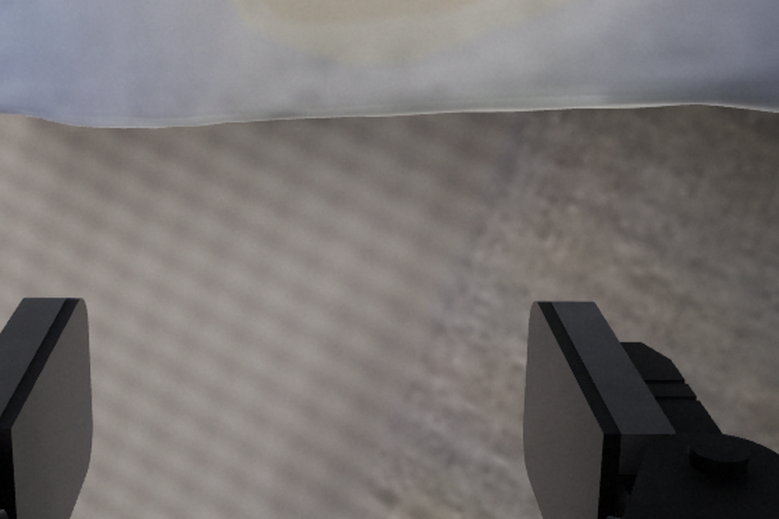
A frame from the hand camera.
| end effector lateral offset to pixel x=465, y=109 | 0.022 m right |
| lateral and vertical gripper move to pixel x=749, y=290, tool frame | 0.091 m right / 0.029 m down |
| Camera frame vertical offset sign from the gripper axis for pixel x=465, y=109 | Up |
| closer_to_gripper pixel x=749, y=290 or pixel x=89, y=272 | Pixel x=749, y=290 |
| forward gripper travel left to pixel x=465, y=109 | 0.042 m |
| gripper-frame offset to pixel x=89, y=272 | 0.054 m left / 0.042 m down / 0.158 m forward |
